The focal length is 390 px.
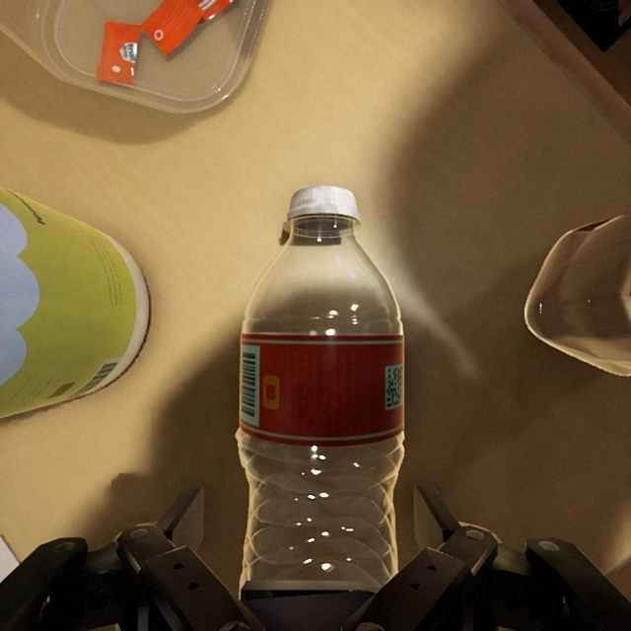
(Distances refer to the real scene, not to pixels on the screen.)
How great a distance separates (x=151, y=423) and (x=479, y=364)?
16.3 centimetres

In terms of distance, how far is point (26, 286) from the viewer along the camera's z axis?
11.1 centimetres

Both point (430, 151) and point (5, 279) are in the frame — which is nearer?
point (5, 279)

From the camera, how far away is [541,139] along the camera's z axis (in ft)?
0.638

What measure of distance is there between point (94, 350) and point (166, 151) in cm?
10.9

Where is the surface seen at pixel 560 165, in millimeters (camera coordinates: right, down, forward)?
(121, -74, 194)

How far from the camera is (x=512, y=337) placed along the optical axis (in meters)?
0.191

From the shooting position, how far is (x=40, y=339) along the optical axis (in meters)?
0.119

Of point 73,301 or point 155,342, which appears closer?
point 73,301

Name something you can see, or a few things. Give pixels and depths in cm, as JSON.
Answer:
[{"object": "clear empty plastic bottle", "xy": [335, 355], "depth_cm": 12.8}]

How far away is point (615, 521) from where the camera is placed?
187 millimetres

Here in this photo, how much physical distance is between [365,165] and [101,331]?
0.142 m

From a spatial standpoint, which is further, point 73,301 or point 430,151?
point 430,151

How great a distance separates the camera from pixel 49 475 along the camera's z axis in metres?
0.195

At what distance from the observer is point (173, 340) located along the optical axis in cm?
19.6

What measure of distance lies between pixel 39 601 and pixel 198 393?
10.6 centimetres

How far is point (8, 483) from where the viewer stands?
19.5 centimetres

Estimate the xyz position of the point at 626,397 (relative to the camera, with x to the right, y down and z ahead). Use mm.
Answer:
(149, 39, 189)
